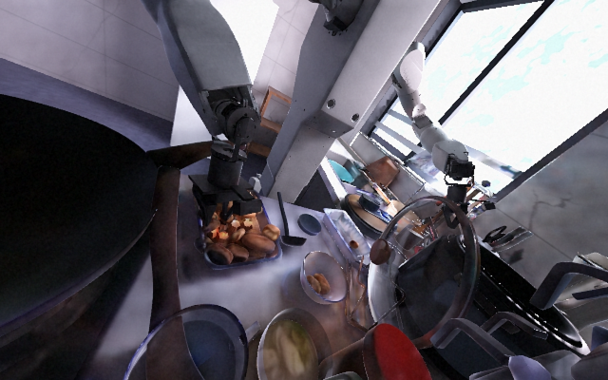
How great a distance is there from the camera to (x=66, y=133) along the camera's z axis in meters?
0.290

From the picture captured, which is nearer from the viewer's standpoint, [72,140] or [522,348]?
[72,140]

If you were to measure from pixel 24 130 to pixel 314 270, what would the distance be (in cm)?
58.2

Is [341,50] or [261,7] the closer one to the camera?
[341,50]

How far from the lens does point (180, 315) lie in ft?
0.841

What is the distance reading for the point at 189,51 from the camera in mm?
249

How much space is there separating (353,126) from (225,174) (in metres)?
0.533

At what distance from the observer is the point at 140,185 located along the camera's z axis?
0.284 m

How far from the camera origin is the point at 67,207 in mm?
268

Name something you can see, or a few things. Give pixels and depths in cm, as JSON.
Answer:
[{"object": "glass pot lid", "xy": [408, 299], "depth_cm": 33.0}, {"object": "long dark brown handle", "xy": [171, 302], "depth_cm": 24.6}]

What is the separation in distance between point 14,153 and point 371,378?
584mm

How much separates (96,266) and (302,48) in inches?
36.05

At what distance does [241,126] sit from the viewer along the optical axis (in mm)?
295

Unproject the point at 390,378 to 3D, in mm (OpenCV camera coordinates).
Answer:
(109, 237, 231)

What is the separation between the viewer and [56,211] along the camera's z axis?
26.1cm

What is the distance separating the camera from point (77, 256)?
0.711 feet

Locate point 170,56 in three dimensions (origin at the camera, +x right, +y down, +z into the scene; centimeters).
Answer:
(-20.6, -20.6, 28.3)

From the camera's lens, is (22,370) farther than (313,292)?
No
